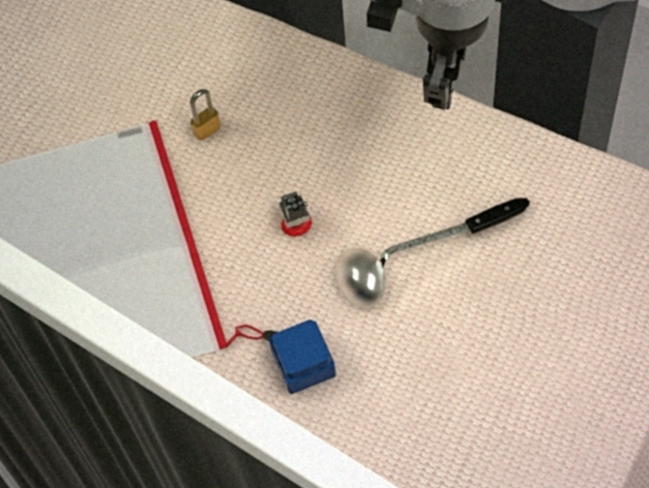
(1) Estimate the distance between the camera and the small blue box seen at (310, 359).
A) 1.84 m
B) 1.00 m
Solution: A) 1.84 m
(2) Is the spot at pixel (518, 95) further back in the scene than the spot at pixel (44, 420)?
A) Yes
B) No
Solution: A) Yes
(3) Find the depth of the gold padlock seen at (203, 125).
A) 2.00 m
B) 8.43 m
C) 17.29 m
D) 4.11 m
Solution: A) 2.00 m
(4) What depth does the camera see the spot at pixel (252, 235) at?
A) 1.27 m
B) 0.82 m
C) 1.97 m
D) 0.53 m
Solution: C) 1.97 m
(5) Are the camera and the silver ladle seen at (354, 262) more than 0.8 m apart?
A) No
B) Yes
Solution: B) Yes
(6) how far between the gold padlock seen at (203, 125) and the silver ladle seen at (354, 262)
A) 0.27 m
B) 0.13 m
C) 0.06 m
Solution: A) 0.27 m
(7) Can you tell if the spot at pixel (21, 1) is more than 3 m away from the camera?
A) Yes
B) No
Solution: B) No
